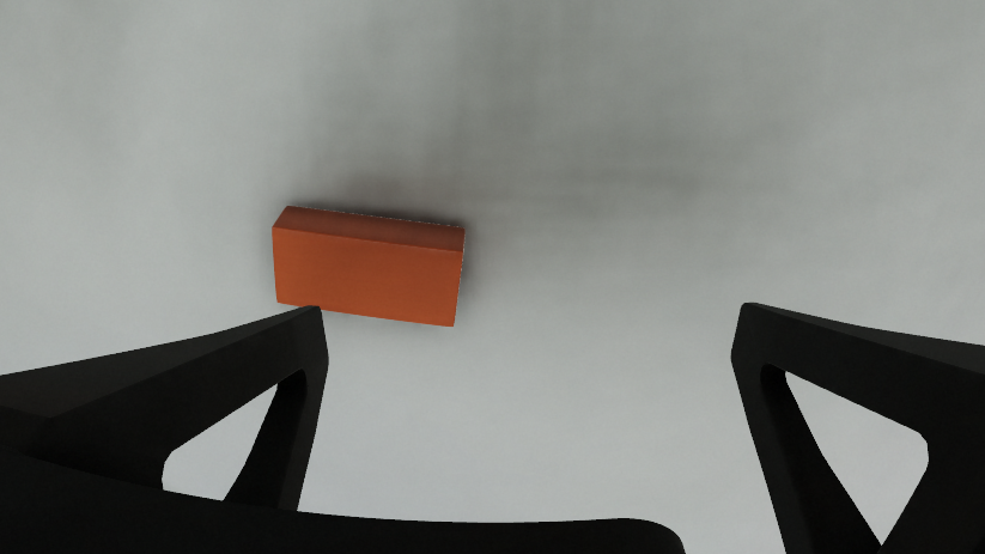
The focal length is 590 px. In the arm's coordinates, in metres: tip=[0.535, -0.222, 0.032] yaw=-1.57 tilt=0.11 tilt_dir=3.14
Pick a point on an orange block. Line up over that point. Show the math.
Orange block: pixel (348, 261)
Where the gripper would land: (521, 191)
Gap right in the picture ≈ -0.051 m
Gap up in the picture ≈ -0.016 m
Picture right, in the arm's axes = (cos(yaw), sin(yaw)) = (cos(-1.57), sin(-1.57)) = (0.001, -1.000)
Picture up, in the arm's axes = (-sin(yaw), cos(yaw)) = (1.000, 0.001)
Move = gap right × picture right + gap up × picture up = -0.051 × (0.001, -1.000) + (-0.016) × (1.000, 0.001) = (-0.016, 0.051) m
Target = tip + move = (0.535, -0.222) + (-0.016, 0.051) = (0.519, -0.171) m
Length of the move = √((-0.016)² + 0.051²) = 0.053 m
Lined up before the move (within 0.02 m)? 0.053 ≥ 0.02, so no
